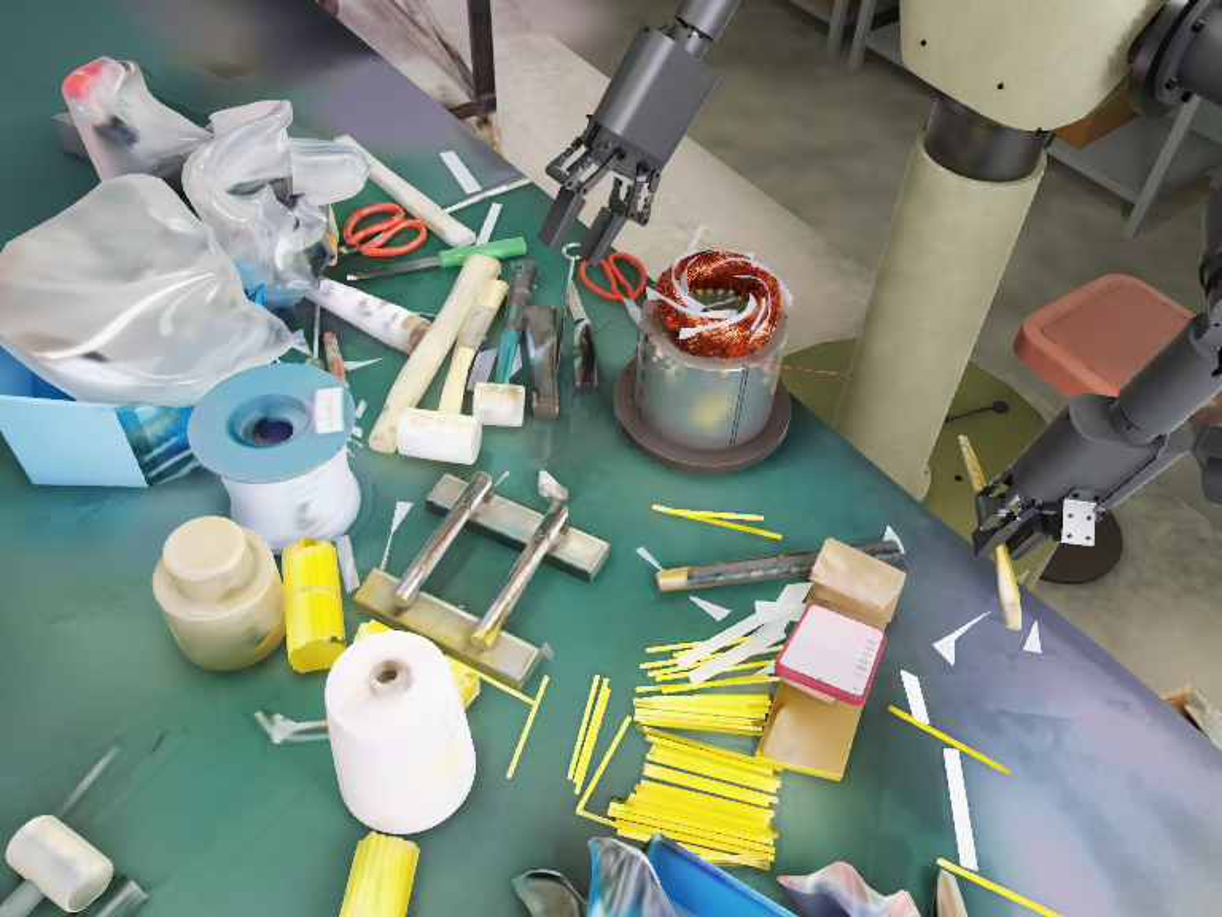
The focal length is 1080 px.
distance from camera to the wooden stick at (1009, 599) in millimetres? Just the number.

937

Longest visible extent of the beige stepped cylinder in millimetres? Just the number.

152

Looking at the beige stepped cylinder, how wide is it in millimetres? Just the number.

104

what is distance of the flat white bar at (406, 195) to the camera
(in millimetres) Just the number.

1497

